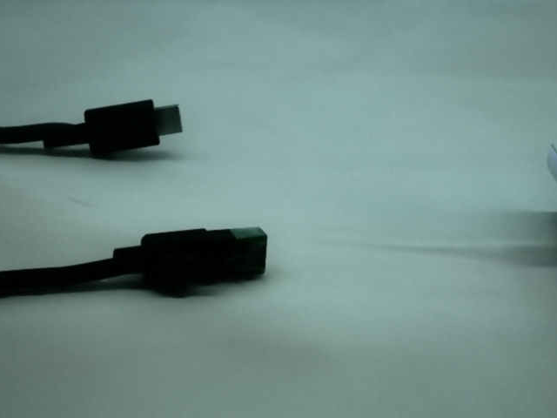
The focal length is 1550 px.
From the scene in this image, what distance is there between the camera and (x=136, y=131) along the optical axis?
0.49 m

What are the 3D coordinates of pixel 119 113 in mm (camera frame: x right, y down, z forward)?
(-50, -30, 492)

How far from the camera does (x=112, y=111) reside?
492 millimetres

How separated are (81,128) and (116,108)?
0.042 ft

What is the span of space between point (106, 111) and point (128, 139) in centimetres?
1.1

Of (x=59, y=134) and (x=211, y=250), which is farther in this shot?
(x=59, y=134)

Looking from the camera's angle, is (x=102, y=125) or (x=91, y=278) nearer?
(x=91, y=278)

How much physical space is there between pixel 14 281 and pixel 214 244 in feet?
0.18

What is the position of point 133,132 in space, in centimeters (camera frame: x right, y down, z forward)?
(-4.6, -2.4, 49.3)

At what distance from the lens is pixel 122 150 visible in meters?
0.49

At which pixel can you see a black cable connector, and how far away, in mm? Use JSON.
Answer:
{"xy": [113, 122], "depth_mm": 492}

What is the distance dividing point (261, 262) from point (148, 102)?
9.0cm

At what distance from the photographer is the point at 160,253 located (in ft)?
1.36

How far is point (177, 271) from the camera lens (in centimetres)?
41.1

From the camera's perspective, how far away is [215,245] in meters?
0.42

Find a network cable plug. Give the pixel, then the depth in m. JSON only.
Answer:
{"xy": [215, 260], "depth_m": 0.414}

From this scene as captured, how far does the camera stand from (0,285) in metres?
0.40

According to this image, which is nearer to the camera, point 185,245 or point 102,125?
point 185,245

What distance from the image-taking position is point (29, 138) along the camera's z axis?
492 mm
